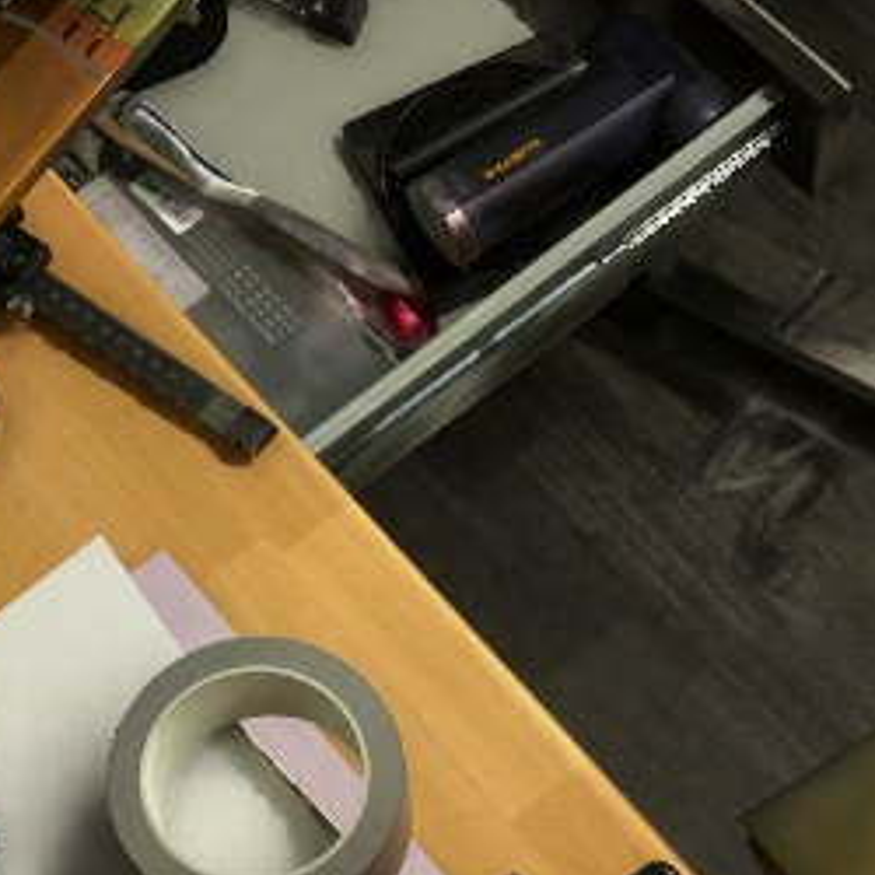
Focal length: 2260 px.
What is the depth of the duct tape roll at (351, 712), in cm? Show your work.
Physical size ≈ 10.3 cm
Edge pixels: (130, 860), (394, 728)
Size in pixels = √((394 − 130)² + (860 − 728)²) = 295 px
Distance from the camera = focal length × physical size / size in pixels = 2260 × 10.3 / 295 = 78.9 cm
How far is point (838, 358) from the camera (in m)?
1.862
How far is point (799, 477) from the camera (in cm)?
191.4
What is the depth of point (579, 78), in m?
1.137
